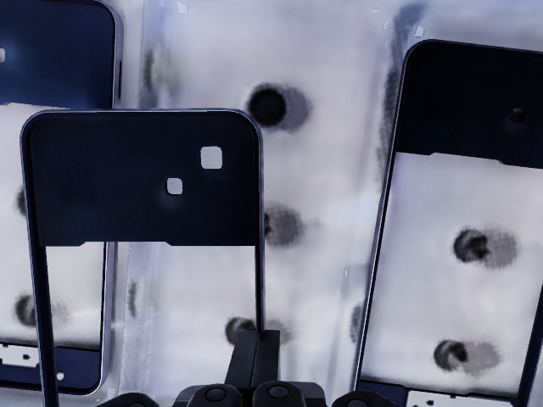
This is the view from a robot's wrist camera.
Operator: Along the camera's viewing axis, how much farther is the surface at (22, 317) than the surface at (36, 168)?
Robot: about 5.9 centimetres
Operator: Check whether the distance from the camera to the surface at (540, 60) is below 30 centimetres.
Robot: yes
Operator: Which object has the greater depth, the surface at (104, 238) or the surface at (288, 268)?
Robot: the surface at (288, 268)
Operator: I'd like to know the distance between the surface at (288, 268) and the surface at (36, 168).
Robot: about 10.4 centimetres
Operator: Depth estimate for the surface at (341, 70), please.
Robot: about 18.7 centimetres
Operator: What distance separates the surface at (140, 367) from the camera?
Robot: about 20.8 centimetres
Operator: How long would a straight line from the surface at (104, 238) to the surface at (341, 70) be?
Robot: about 10.9 centimetres
